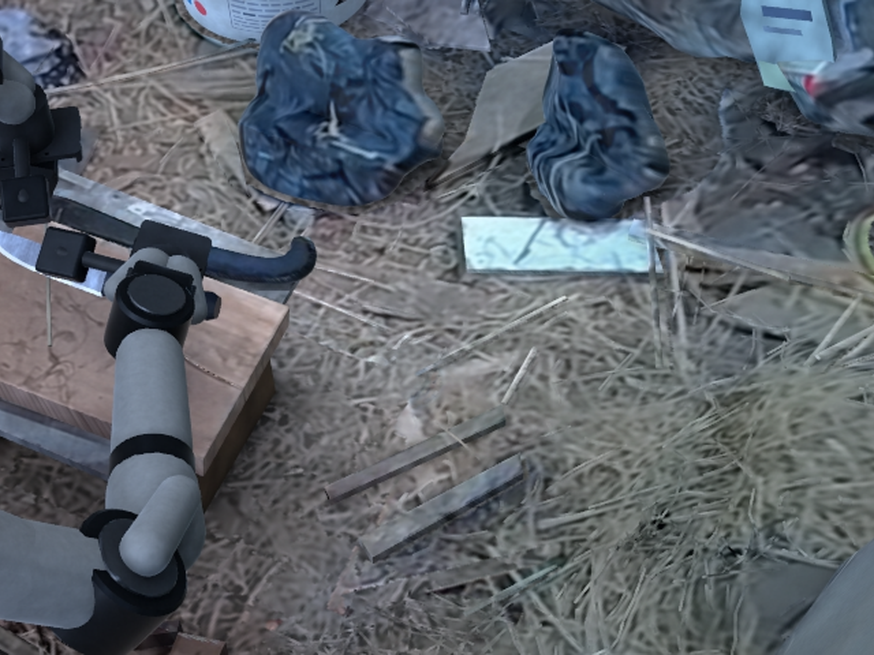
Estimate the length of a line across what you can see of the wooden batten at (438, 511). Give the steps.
Real size ≈ 19.0 cm
Edges: (364, 551), (522, 467)
Size in the image = √((522 - 364)² + (551 - 467)²) = 179 px
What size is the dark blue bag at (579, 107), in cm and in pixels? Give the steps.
Real size ≈ 22.1 cm
Edges: (554, 35), (617, 214)
Size in the image = √((617 - 554)² + (214 - 35)²) = 190 px
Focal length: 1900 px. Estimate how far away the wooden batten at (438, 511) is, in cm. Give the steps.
Depth = focal length × real size / size in the image = 1900 × 19.0 / 179 = 201.7 cm
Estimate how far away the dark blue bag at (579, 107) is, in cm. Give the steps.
Depth = focal length × real size / size in the image = 1900 × 22.1 / 190 = 221.0 cm
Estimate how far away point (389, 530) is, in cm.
194.8
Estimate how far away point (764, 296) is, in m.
2.163
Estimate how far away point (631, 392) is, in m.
2.077
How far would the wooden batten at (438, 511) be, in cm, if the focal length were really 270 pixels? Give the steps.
Depth = focal length × real size / size in the image = 270 × 19.0 / 179 = 28.7 cm
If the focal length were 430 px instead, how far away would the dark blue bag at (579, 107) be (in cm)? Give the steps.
Depth = focal length × real size / size in the image = 430 × 22.1 / 190 = 50.0 cm
